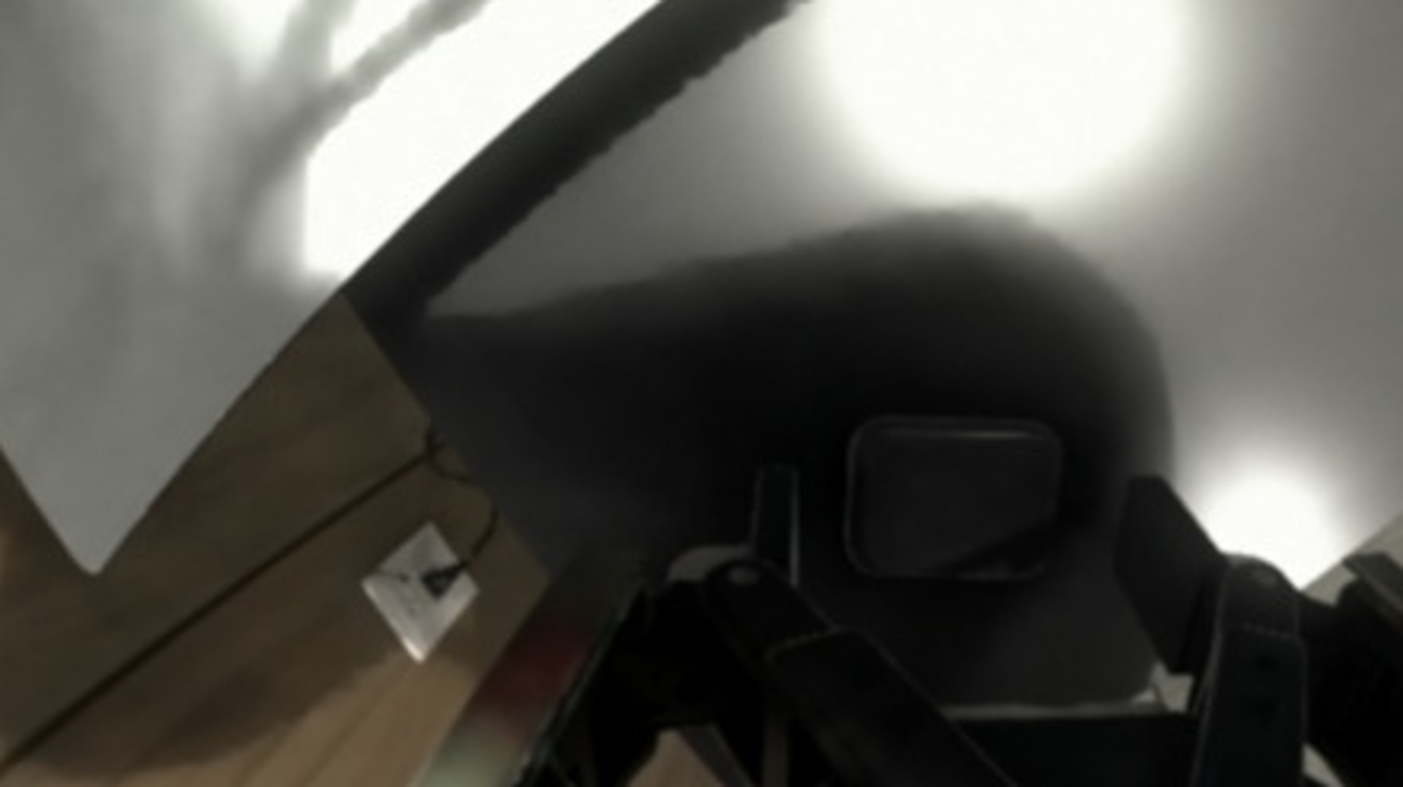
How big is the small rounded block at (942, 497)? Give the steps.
Physical size ≈ 4.2 cm
Opposite edges: (848, 494), (1058, 501)
Size in pixels = √((1058 − 848)² + (501 − 494)²) = 210 px
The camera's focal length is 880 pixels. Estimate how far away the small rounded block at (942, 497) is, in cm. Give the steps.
Distance from the camera = focal length × physical size / size in pixels = 880 × 4.2 / 210 = 17.6 cm
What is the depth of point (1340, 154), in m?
0.15
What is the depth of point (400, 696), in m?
0.63
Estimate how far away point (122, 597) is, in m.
0.43
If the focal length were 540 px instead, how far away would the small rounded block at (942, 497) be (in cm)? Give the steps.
Distance from the camera = focal length × physical size / size in pixels = 540 × 4.2 / 210 = 10.8 cm
